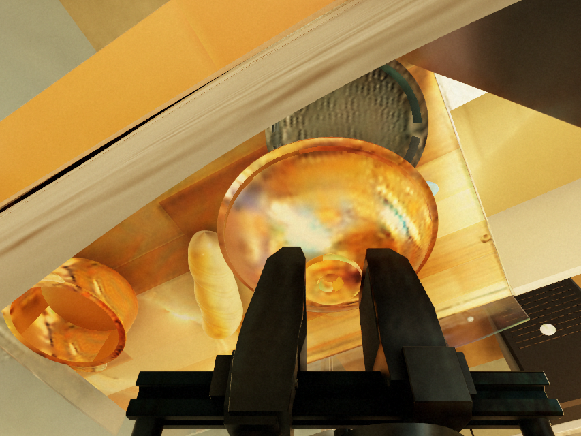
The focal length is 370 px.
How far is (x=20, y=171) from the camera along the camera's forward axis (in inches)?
10.22

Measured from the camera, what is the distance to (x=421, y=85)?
212 mm

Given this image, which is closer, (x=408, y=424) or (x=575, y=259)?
(x=408, y=424)

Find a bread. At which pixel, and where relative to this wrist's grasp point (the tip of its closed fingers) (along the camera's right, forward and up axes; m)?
[225,315], offset (-0.063, 0.160, -0.058)

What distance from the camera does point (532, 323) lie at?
24.72 inches

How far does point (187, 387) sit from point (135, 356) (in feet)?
0.98

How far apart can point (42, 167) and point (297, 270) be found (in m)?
0.23

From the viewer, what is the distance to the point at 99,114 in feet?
0.77

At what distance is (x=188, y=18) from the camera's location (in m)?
0.20

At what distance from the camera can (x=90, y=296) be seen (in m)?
0.26

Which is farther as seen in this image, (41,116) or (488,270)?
(488,270)

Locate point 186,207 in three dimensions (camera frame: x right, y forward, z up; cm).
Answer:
(-7.4, 26.5, 0.7)

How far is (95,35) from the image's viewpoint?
28.18 inches

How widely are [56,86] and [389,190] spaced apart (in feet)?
0.72

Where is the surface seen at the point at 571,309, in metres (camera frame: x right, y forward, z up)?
(0.485, 0.611, -0.159)

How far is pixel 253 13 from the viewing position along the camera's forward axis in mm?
201

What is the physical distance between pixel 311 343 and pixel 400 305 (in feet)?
0.82

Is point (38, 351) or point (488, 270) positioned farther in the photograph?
point (38, 351)
